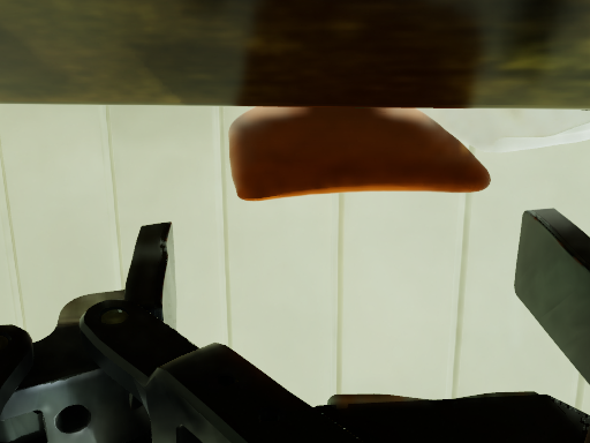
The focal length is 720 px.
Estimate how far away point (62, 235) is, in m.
0.555
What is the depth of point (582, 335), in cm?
13.5
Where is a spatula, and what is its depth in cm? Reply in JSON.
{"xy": [337, 152], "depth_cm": 15.4}
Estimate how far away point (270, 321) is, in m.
0.539
